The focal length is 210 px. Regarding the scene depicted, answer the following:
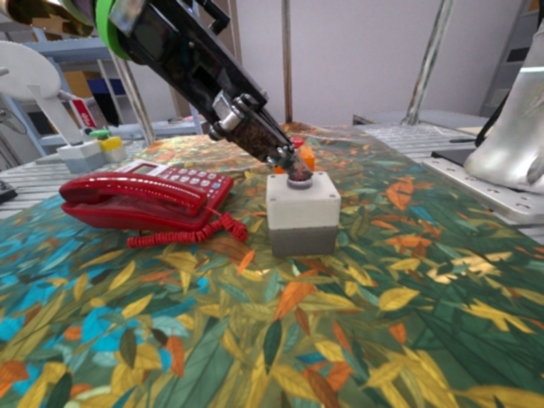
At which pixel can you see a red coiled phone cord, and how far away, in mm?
[167, 238], 275 mm

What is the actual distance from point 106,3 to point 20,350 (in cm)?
27.7

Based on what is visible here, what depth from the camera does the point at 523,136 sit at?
0.301 metres

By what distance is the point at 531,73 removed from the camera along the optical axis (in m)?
0.286

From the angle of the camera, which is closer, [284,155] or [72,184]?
[284,155]

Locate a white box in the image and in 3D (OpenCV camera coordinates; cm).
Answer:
(314, 221), at (4.5, 1.8, 22.0)

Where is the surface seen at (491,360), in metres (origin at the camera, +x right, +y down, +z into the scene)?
(0.155, 0.110, 0.147)

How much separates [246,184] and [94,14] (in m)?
0.311

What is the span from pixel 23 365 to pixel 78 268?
112 mm

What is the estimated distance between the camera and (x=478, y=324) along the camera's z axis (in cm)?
16.8

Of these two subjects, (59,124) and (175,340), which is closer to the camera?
(175,340)

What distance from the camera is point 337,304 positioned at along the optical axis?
19.2 centimetres

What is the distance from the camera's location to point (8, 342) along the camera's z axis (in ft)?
0.600

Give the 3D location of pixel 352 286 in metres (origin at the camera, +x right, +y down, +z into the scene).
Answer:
(0.078, 0.080, 0.204)

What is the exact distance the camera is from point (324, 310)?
18.8cm

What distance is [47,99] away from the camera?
2.293 ft

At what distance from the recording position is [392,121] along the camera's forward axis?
1435mm

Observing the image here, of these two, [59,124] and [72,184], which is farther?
[59,124]

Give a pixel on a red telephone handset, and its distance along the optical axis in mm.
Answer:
[104,184], 270 mm

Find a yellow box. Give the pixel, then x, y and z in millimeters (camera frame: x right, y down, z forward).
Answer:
(111, 155), at (-499, -152, 650)

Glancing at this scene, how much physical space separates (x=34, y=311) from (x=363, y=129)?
94.8 centimetres
